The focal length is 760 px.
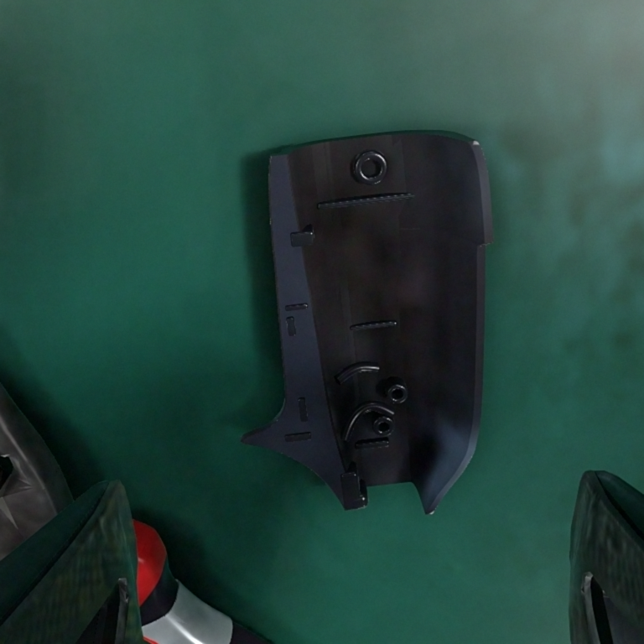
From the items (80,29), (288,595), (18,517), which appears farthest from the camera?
(288,595)

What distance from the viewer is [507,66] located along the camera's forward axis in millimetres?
128

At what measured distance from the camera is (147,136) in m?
0.131

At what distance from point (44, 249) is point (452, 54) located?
80 millimetres

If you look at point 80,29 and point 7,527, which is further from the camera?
point 7,527

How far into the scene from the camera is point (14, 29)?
0.407 ft

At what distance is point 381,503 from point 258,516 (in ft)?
0.088

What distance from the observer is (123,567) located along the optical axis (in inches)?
3.56

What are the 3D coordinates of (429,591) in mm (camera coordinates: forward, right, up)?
(174, 25, -62)

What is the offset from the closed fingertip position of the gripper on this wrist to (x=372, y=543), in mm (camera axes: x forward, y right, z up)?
(71, 8, -24)

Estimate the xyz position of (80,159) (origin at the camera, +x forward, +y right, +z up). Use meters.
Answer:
(0.133, -0.042, 0.028)

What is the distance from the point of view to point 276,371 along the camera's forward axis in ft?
0.493

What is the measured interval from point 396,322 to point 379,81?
0.142 feet

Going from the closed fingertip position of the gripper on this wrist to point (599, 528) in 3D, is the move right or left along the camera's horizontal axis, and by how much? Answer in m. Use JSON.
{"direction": "right", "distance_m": 0.028}

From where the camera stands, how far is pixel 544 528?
0.167 meters

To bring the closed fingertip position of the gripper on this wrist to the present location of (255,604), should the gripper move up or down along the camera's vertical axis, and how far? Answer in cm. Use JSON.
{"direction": "down", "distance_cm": 4.0}

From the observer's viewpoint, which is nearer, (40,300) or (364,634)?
(40,300)

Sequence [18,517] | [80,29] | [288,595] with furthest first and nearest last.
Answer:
[288,595]
[18,517]
[80,29]

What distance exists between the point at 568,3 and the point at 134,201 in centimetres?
8.1

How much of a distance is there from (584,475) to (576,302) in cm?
5.9

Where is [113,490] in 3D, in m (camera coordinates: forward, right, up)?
(0.092, -0.025, -0.021)

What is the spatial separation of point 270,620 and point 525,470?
69 millimetres

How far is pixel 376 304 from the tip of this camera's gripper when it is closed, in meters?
0.054

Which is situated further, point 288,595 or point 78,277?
point 288,595

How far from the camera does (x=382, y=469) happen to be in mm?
155

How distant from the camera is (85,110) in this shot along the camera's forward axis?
129mm

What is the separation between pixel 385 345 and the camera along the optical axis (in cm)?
14.5
